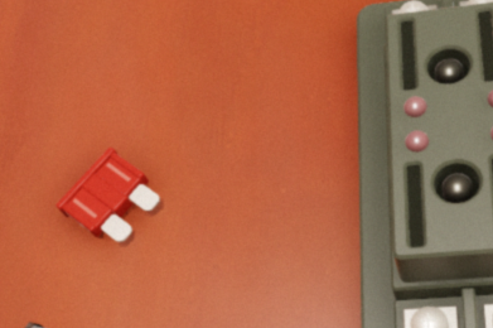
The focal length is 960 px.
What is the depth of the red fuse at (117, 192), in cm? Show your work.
Actual size ≈ 1.8 cm
Edges: (84, 228), (138, 170)
Apparent size = √((138 - 84)² + (228 - 170)²) = 79 px
Distance = focal length · actual size / apparent size = 960 · 1.8 / 79 = 21.9 cm
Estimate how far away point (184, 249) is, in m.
0.219
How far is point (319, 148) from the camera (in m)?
0.223
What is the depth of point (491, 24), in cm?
19.7
